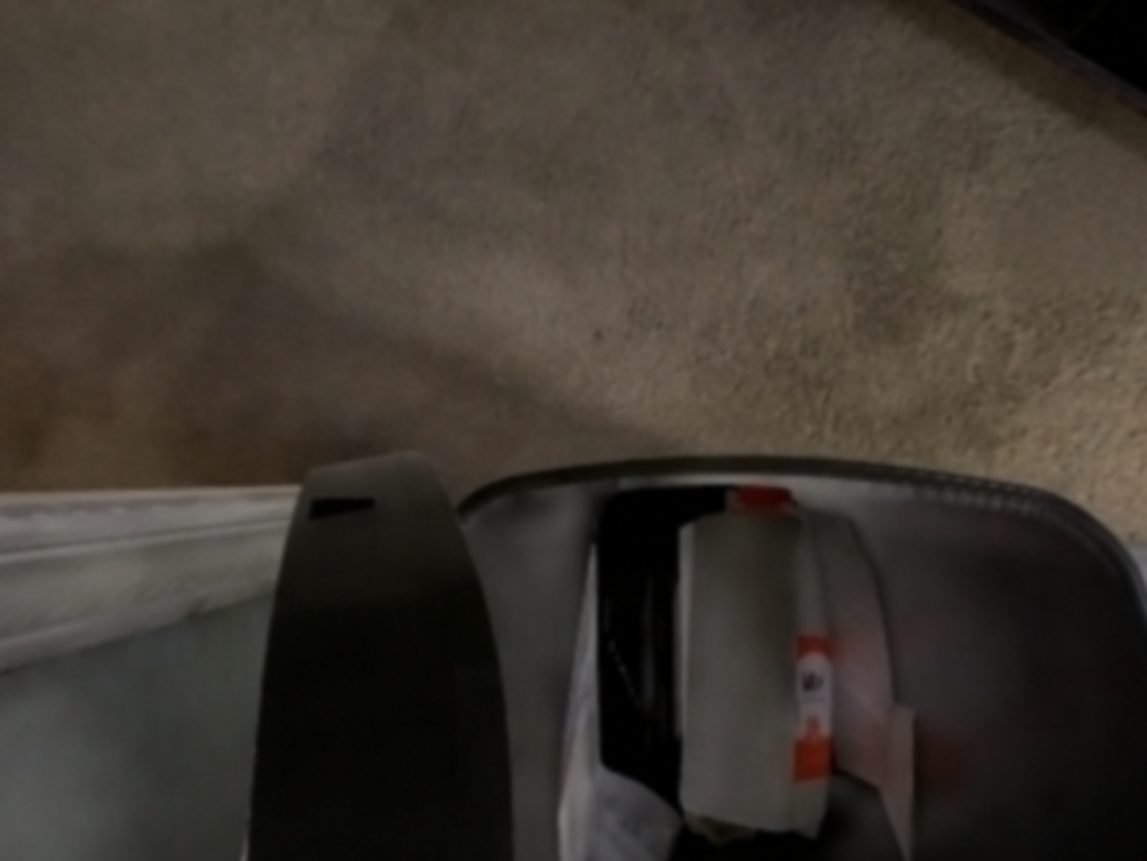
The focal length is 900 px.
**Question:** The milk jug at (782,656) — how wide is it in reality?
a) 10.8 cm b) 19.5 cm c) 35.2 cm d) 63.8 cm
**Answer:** a

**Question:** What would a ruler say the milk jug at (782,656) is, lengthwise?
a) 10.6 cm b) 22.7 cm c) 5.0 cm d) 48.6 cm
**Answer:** b

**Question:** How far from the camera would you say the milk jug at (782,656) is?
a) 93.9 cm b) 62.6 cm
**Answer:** b

